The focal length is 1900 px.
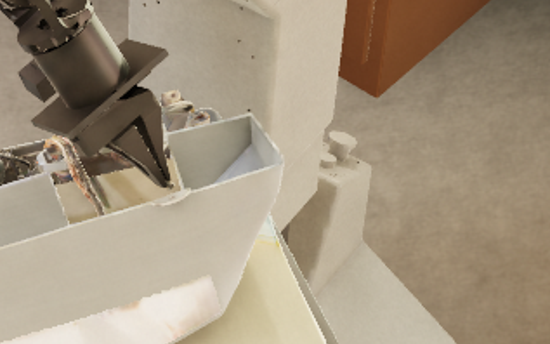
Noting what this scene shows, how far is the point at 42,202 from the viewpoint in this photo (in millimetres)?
1551

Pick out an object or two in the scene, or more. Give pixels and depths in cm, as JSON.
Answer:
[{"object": "light grey panel", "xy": [9, 303], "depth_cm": 146.7}]

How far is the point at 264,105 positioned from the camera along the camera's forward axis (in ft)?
6.507

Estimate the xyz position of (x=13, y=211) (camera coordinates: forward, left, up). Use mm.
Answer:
(1548, 214, -32)

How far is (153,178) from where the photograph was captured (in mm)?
1488

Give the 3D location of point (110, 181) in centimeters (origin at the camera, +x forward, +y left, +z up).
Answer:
(161.9, 14.0, -0.8)

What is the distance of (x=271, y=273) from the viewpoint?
158.8cm

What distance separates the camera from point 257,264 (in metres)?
1.589

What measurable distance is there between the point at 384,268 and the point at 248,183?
3.932 ft

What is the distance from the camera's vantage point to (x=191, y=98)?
6.703 ft

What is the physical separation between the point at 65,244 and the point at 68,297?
1.87 inches

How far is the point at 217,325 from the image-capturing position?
1551mm

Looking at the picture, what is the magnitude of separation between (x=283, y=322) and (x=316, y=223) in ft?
3.084

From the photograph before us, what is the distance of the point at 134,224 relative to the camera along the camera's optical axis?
1.465 metres

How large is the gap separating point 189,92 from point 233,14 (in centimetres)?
14.6
